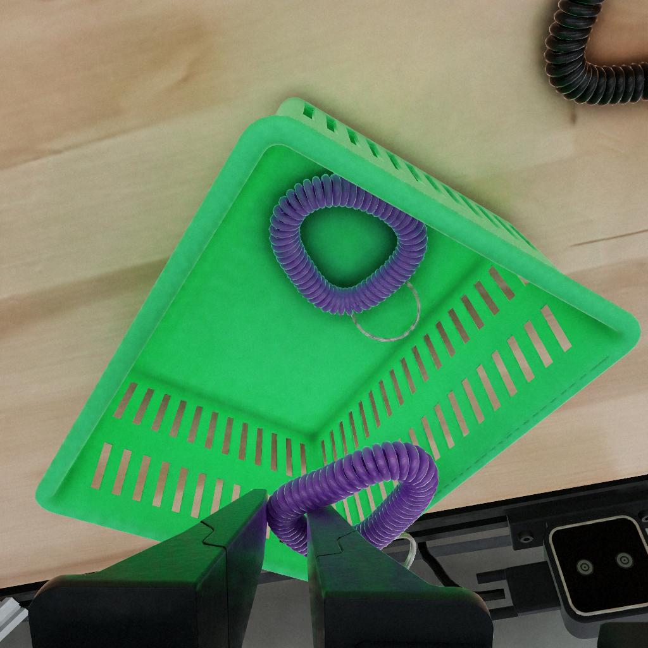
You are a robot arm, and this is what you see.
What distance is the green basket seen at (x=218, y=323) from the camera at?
Estimated at 235 mm.
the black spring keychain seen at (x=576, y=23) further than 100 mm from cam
Yes.
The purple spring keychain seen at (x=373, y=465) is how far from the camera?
156 mm, roughly.
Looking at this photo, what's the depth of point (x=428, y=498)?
Roughly 165 mm from the viewpoint.
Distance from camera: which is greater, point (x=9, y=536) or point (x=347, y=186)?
Point (x=9, y=536), I'd say.
